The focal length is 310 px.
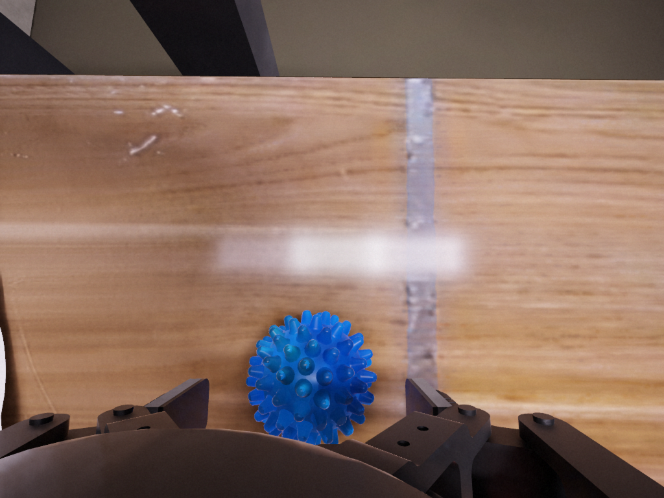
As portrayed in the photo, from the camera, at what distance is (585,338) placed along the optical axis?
0.647 feet

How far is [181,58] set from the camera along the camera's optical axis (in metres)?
0.52

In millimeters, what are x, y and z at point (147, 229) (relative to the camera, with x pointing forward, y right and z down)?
(207, -124, -13)

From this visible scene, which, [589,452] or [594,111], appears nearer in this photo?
[589,452]

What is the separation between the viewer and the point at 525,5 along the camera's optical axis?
3.941 feet

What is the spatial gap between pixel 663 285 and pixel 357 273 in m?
0.20

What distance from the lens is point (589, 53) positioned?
1.17 metres

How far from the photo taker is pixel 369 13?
1.20m

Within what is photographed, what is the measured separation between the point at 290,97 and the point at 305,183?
0.06m

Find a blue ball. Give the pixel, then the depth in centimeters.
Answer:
(317,373), 13.9 centimeters

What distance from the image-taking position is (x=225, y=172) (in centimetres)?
21.2

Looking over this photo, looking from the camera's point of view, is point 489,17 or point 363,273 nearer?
point 363,273

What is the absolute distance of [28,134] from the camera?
21.6 centimetres

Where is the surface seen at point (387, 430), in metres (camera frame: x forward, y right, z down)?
(0.067, 0.012, 0.040)

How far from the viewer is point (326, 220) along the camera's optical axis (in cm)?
20.8

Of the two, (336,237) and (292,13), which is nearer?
(336,237)

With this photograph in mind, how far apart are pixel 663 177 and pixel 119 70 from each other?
1543mm

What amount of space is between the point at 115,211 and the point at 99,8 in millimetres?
1551
